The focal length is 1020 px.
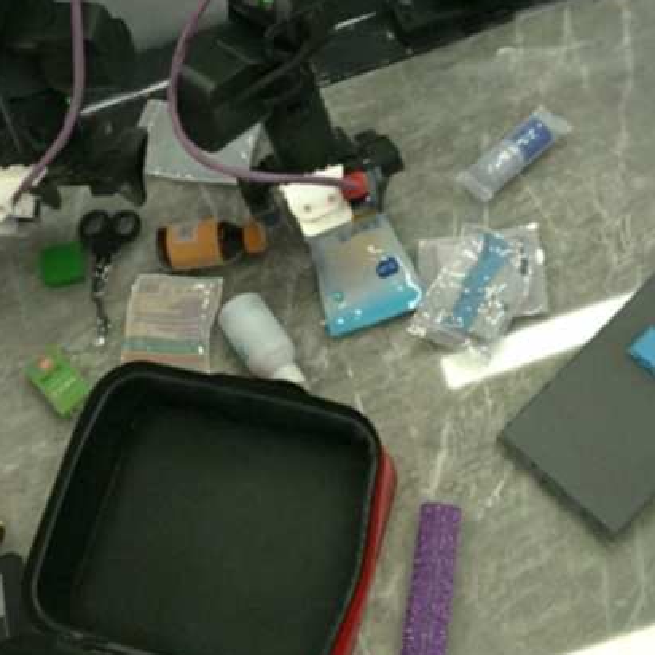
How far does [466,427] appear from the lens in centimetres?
89.2

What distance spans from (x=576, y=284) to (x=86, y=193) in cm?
50.3

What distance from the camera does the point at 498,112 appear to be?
1.01 m

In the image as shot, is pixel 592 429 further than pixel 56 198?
No

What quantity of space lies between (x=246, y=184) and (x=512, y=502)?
0.36 m

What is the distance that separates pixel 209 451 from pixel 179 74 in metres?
0.33

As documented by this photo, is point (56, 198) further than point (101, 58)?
Yes

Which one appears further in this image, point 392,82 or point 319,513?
point 392,82

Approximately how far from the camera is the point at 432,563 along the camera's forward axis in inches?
32.20

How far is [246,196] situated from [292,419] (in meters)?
0.20

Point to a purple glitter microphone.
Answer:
(440,536)

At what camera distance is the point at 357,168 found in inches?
33.58

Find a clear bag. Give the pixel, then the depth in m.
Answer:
[502,262], 0.915 m

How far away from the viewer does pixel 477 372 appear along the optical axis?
91.0 cm

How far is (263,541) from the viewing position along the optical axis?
0.88 meters

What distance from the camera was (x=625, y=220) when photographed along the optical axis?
94.1cm

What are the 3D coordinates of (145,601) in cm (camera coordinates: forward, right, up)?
(87.5, -15.3, -23.1)

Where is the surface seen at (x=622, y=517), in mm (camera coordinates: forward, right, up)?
(814, 237, -153)

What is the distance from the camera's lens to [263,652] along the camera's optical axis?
33.09 inches
